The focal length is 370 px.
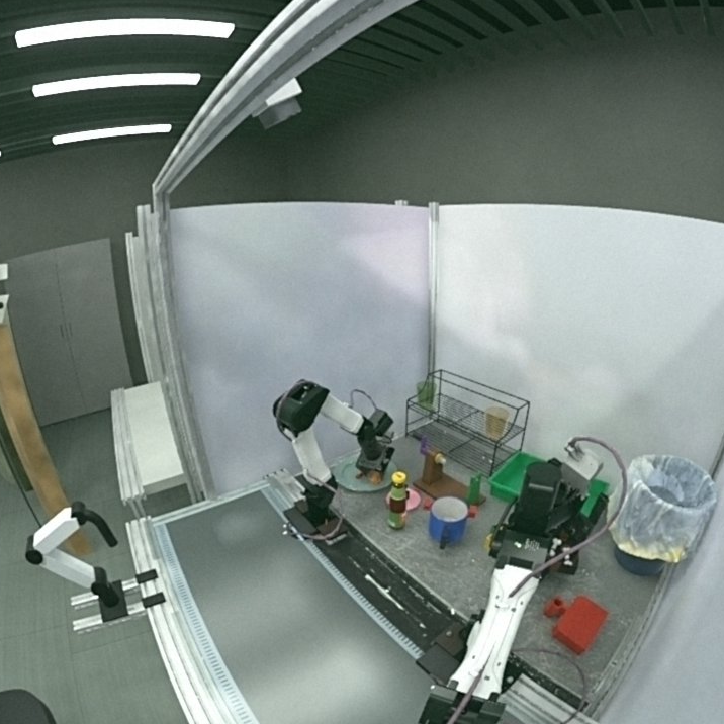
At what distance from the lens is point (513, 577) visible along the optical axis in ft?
1.326

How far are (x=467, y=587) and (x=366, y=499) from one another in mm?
455

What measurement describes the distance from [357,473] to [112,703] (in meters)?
1.481

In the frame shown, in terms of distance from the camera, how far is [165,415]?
5.630 ft

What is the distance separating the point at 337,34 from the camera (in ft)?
0.655

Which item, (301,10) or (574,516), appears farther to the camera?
(574,516)

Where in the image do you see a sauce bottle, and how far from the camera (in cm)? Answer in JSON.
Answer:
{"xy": [394, 501], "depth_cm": 97.3}

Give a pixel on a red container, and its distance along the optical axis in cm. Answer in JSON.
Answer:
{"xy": [575, 627], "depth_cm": 58.5}

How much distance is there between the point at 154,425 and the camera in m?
1.612

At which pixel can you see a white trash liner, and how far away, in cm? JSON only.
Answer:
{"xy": [669, 501], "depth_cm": 76.8}

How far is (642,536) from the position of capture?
0.667 metres

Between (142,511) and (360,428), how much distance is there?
88.4 cm

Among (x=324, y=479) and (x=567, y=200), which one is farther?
(x=567, y=200)

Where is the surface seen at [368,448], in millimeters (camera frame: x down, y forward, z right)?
(259, 1103, 20)

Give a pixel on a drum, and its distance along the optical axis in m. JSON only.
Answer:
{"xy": [449, 530], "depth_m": 0.905}

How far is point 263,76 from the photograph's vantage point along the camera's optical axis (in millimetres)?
262

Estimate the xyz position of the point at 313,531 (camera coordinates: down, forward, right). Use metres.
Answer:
(0.482, 0.987, -0.136)

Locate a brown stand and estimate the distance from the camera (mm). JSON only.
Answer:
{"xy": [430, 485], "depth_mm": 1181}

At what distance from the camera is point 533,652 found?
583 mm

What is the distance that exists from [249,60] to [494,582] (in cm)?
65.4

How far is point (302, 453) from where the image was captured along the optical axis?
91.9 centimetres

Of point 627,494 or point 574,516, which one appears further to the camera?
point 627,494
